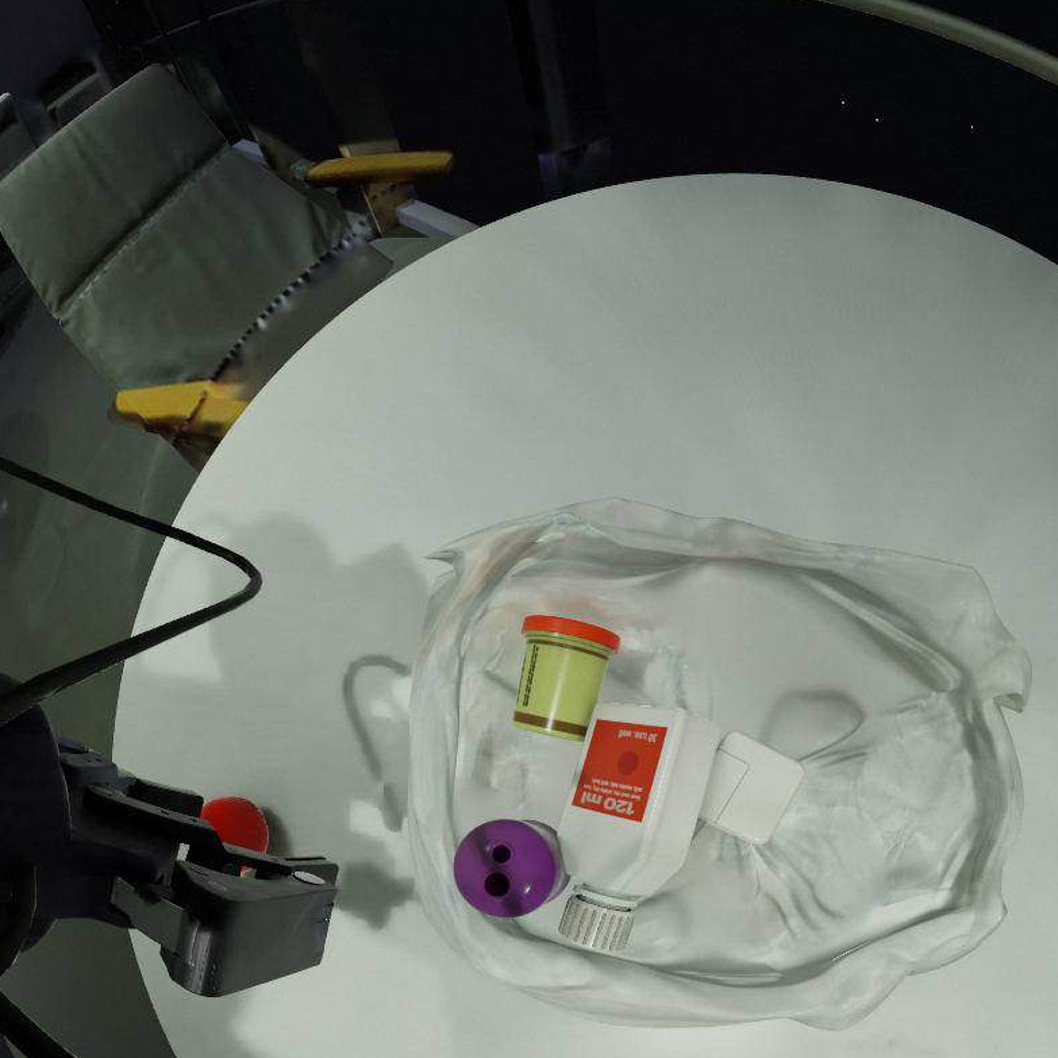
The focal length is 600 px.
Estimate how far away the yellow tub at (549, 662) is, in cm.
28.5
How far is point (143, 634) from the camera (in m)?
0.137
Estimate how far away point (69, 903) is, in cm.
8.2
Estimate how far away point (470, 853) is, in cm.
22.4
